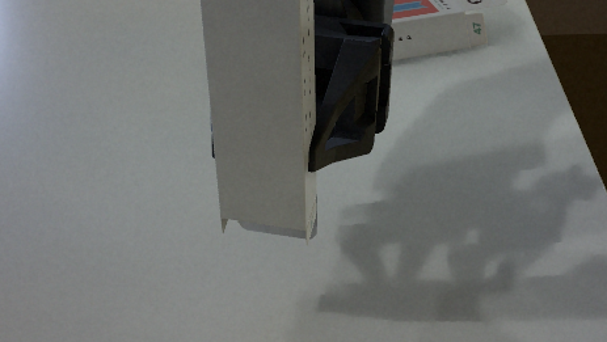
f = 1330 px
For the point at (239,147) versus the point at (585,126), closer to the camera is the point at (239,147).
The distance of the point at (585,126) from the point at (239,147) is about 138.2cm.
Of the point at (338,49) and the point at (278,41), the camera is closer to the point at (278,41).
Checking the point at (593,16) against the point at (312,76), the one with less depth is the point at (312,76).
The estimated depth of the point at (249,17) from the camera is 61.3cm.
